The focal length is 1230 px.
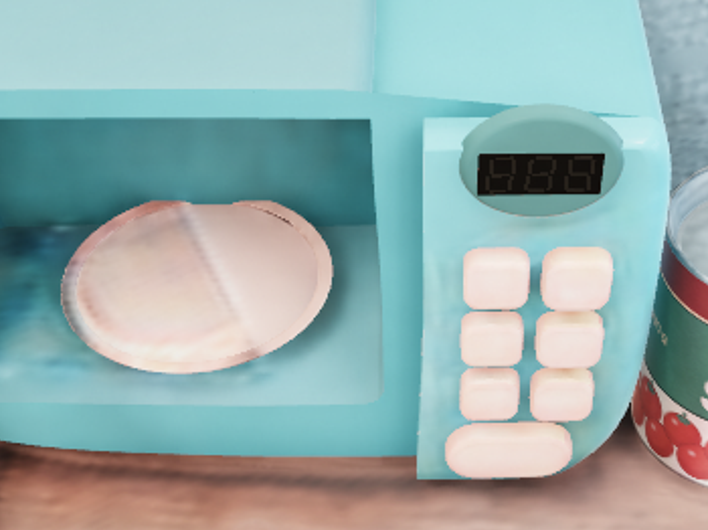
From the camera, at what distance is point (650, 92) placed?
314mm

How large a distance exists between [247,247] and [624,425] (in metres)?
0.140

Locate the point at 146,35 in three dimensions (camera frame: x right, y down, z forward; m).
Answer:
(-0.052, -0.058, 0.324)

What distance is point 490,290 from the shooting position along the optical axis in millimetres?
321

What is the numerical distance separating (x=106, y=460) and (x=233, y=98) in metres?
0.150

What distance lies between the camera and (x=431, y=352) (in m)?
0.346

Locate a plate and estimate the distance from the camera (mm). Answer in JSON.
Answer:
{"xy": [243, 302], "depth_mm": 401}

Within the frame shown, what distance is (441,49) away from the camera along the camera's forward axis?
0.331 metres

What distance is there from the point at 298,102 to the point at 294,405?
0.111m

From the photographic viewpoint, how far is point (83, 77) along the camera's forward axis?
310 mm

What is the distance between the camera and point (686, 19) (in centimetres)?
39.2

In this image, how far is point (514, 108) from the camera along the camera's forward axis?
29.3cm

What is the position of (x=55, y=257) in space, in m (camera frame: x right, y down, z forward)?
(-0.102, -0.002, 0.435)

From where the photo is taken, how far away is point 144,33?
32.5cm

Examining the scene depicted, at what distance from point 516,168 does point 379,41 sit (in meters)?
0.060
